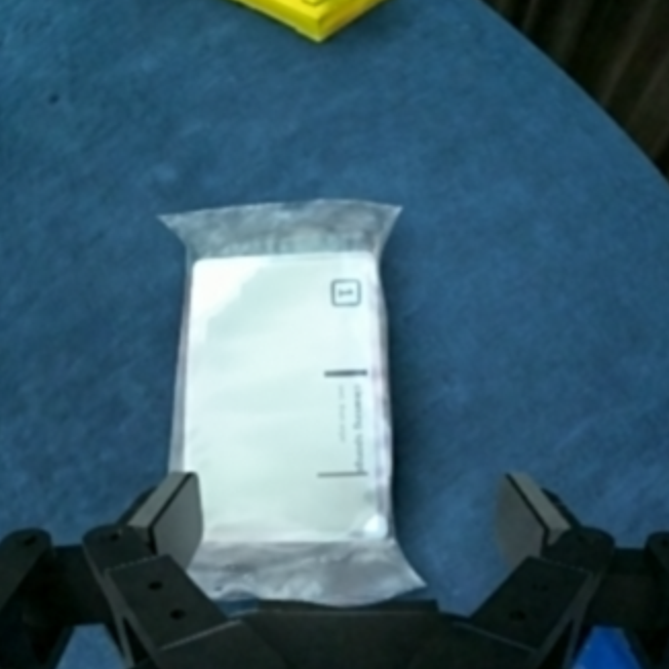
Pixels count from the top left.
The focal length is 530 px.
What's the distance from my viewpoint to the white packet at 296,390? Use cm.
Approximately 17.5 cm.
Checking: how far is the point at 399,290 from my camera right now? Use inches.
Approximately 8.7 in.
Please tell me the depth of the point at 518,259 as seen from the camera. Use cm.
Approximately 22.3 cm.
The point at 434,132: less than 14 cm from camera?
No.
